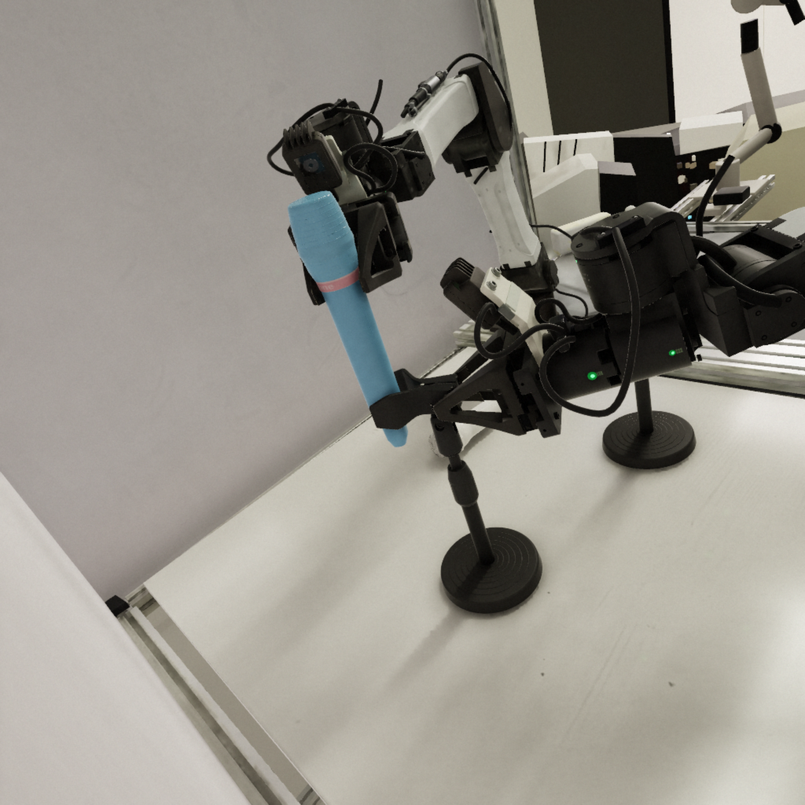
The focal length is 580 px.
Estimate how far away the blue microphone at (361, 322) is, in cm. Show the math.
Real size ~ 17.9 cm
Edge pixels: (304, 197), (393, 392)
Apparent size = sqrt((393 - 304)**2 + (392 - 197)**2) = 214 px
Distance from the camera = focal length * real size / apparent size = 580 * 17.9 / 214 = 48.5 cm
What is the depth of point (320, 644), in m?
0.625
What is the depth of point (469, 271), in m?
0.449
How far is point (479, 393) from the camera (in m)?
0.526
